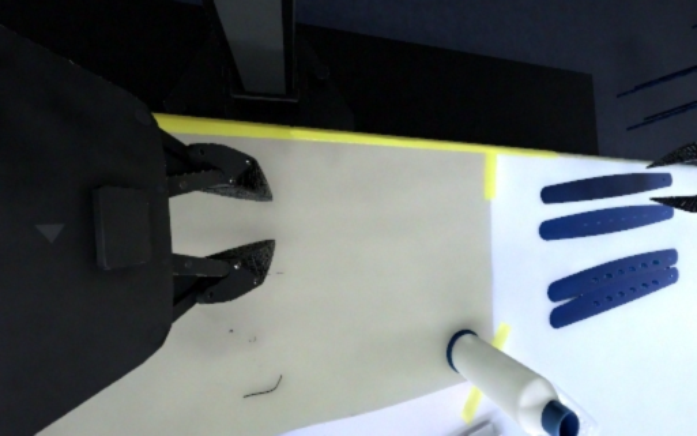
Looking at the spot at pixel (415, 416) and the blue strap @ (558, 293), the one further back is the blue strap @ (558, 293).
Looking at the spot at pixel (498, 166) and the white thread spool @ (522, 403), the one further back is the spot at pixel (498, 166).
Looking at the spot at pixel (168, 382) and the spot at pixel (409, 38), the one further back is the spot at pixel (409, 38).
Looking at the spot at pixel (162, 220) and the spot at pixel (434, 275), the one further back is the spot at pixel (434, 275).
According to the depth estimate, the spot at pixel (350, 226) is 0.244 metres from the camera.
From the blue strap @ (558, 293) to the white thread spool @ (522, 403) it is 0.239 metres.
